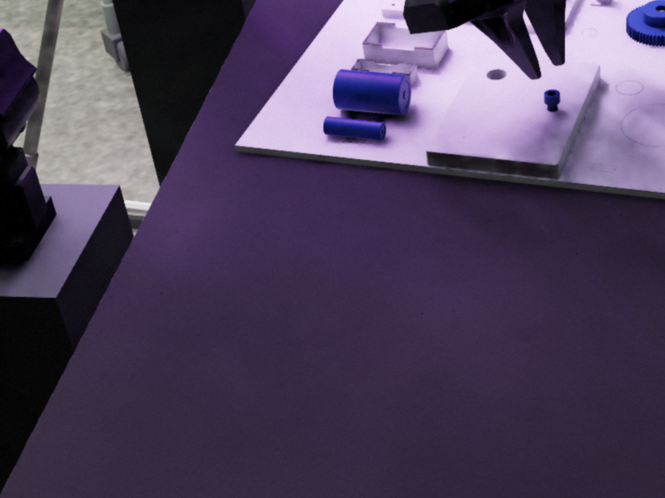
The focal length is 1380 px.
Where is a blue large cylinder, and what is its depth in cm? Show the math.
Pixel: (373, 91)
Edges: (333, 88), (411, 95)
Size in the image = √((411 - 333)² + (95 - 88)²) = 78 px
Actual size ≈ 6.6 cm
Distance = focal length · actual size / size in the image = 1380 · 6.6 / 78 = 116.8 cm
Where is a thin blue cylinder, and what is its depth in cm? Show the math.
Pixel: (355, 128)
Edges: (323, 125), (385, 131)
Size in the image = √((385 - 323)² + (131 - 125)²) = 62 px
Actual size ≈ 5.2 cm
Distance = focal length · actual size / size in the image = 1380 · 5.2 / 62 = 115.7 cm
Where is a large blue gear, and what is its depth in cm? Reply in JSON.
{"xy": [662, 32], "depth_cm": 119.7}
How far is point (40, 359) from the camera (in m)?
1.044
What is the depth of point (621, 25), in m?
1.233
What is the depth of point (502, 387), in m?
0.884
